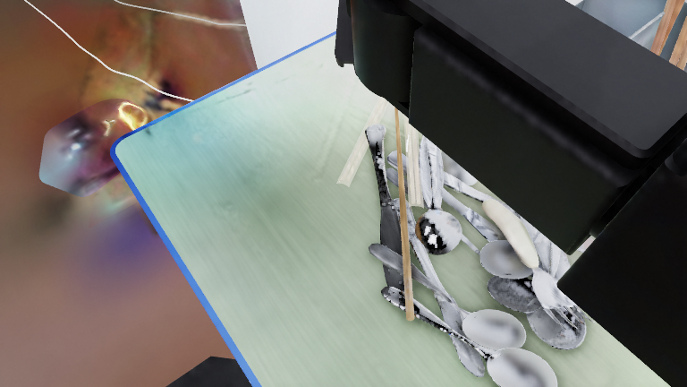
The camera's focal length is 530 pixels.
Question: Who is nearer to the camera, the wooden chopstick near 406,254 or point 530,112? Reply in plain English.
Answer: When the wooden chopstick near 406,254 and point 530,112 are compared by distance to the camera, the closer is point 530,112.

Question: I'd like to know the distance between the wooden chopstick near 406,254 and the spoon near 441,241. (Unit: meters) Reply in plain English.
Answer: The straight-line distance between the wooden chopstick near 406,254 and the spoon near 441,241 is 0.039 m.

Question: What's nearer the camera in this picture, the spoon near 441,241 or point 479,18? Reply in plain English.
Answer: Of the spoon near 441,241 and point 479,18, the camera is closer to point 479,18.

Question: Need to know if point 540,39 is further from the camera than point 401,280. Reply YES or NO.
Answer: NO

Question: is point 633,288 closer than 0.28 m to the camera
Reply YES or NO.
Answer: YES

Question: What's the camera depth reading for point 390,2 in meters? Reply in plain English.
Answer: In this image, the depth of point 390,2 is roughly 0.231 m.

